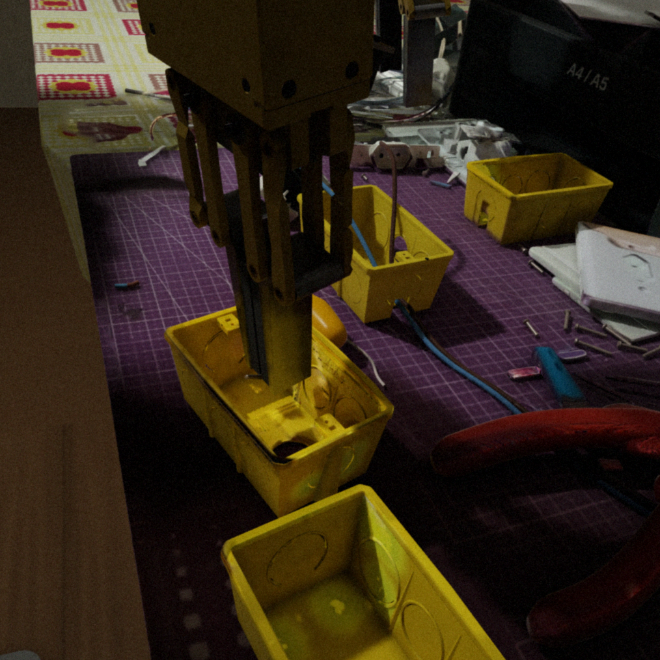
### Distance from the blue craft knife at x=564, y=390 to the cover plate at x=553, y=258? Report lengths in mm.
153

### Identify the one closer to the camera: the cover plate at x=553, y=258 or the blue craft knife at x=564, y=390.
blue craft knife

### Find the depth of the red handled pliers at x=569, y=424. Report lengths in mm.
330

